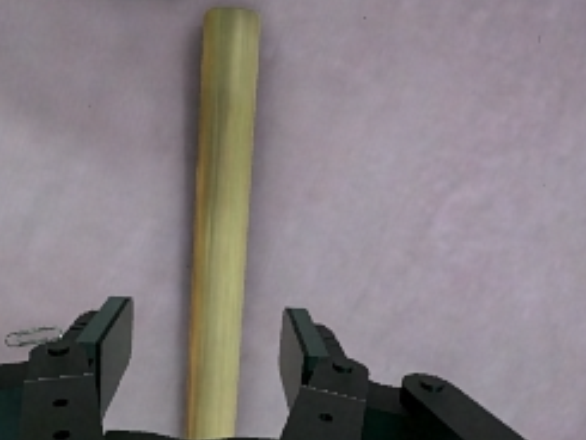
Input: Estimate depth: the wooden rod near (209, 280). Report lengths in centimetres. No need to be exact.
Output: ~22cm
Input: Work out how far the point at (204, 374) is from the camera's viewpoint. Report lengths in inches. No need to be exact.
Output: ~9in
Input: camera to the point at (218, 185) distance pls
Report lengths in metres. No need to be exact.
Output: ~0.21m
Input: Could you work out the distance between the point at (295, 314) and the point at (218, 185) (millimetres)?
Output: ~89mm
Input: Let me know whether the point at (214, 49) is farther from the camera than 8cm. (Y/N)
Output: Y
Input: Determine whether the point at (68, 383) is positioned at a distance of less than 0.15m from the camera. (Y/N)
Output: Y
